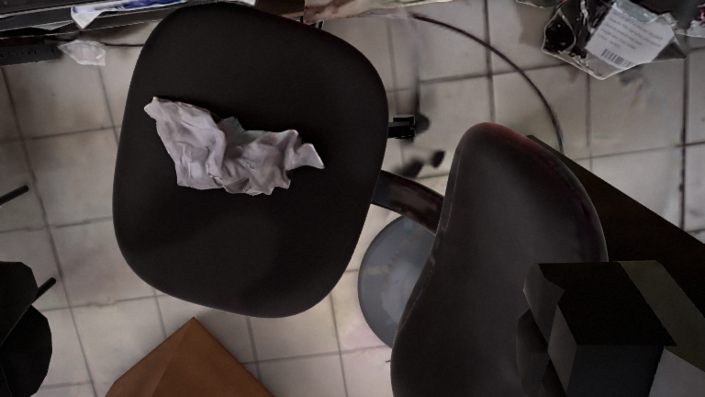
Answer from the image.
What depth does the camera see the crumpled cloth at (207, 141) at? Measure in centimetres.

86.7

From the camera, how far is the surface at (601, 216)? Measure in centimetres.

84.4

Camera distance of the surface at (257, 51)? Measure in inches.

33.4

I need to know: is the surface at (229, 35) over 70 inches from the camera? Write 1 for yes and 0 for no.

0

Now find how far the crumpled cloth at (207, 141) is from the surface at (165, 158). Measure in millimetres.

77

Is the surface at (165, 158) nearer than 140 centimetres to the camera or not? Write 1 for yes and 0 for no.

1

